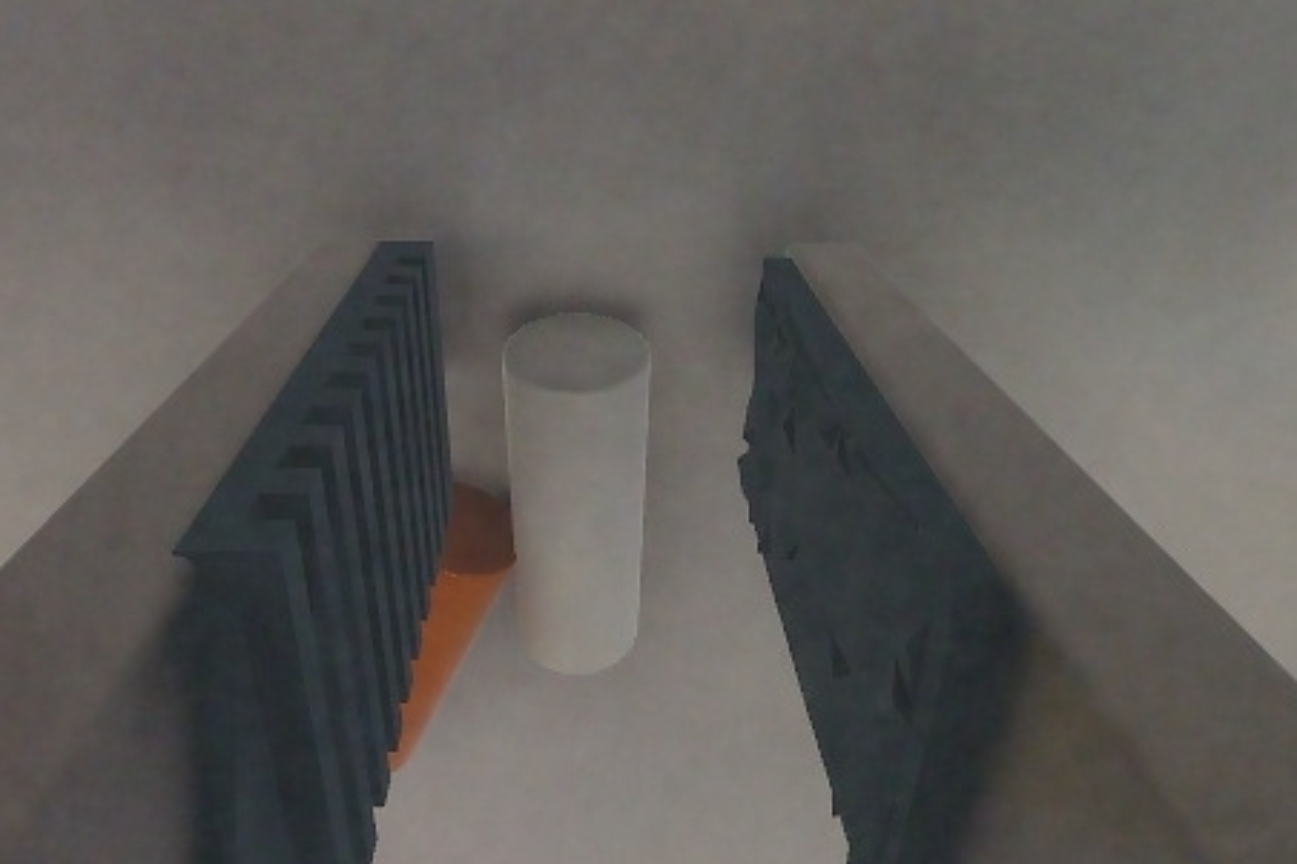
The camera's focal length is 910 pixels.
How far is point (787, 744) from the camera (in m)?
0.139
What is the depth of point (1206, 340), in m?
0.099
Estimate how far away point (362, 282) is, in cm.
6.2
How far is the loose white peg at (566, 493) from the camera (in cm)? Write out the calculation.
Physical size: about 1.3 cm
Endpoints: (511, 493), (642, 493)
Apparent size = 642 - 511 = 131 px
Depth = focal length * physical size / apparent size = 910 * 1.3 / 131 = 9.0 cm
